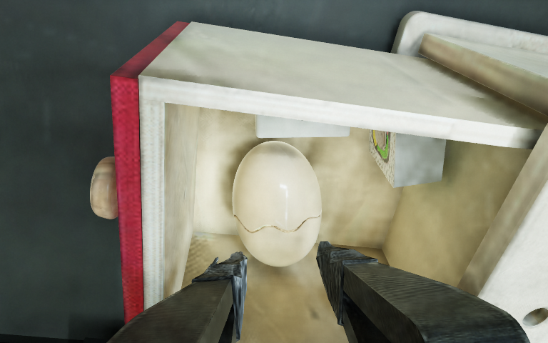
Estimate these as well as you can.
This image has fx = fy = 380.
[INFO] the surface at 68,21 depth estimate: 0.16 m
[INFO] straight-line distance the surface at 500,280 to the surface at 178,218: 0.10 m
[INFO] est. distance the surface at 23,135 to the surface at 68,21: 0.06 m
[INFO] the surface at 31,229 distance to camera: 0.21 m
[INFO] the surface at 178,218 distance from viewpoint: 0.13 m
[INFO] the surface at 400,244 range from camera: 0.20 m
